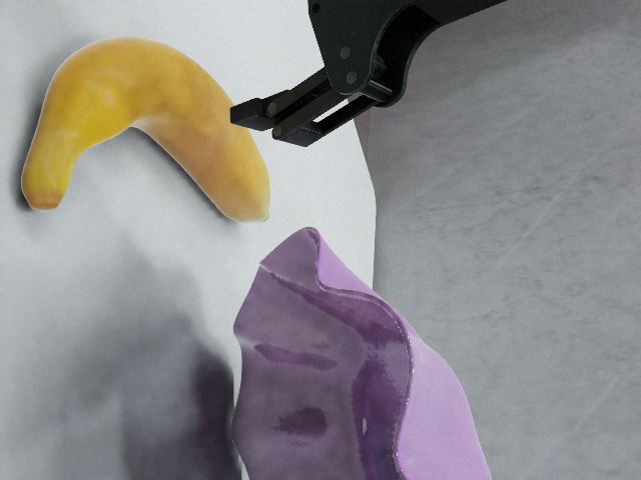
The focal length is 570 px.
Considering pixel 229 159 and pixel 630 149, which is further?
pixel 630 149

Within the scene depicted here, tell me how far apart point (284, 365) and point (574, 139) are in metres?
0.758

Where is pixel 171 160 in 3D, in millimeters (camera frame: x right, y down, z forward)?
(-82, -44, 310)

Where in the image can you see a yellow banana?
[168,81]

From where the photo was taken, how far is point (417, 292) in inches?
31.42

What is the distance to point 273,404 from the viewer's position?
0.339m

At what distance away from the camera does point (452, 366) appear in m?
0.712

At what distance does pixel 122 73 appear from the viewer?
0.726ft

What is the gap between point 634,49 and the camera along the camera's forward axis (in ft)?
3.308

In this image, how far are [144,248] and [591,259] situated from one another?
0.661 metres

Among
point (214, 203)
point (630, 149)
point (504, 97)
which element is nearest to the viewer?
point (214, 203)

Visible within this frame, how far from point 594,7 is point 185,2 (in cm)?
104.7

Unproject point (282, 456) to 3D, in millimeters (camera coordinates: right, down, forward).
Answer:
(-22, 129, 337)

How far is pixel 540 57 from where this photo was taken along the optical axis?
42.22 inches

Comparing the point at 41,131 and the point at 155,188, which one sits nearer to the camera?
the point at 41,131

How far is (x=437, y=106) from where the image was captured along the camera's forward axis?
1.061m

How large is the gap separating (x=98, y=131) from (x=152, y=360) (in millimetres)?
114

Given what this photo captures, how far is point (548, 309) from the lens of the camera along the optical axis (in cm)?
73.0
